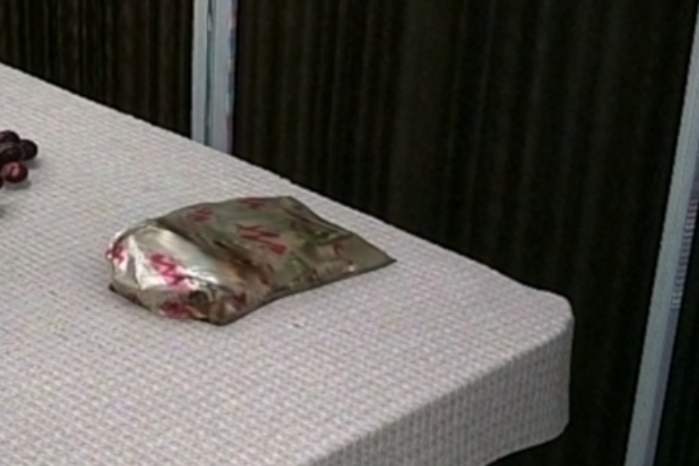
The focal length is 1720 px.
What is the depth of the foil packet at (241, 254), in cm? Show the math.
Actual size: about 17.2 cm
Endpoints: (115, 293), (337, 225)
Size in pixels = sqrt((337 - 115)^2 + (293 - 225)^2) = 232 px
Depth = focal length * actual size / size in pixels = 1720 * 17.2 / 232 = 127.5 cm
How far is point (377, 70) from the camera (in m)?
1.55
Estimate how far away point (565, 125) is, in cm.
145.6
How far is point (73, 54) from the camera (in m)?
1.86
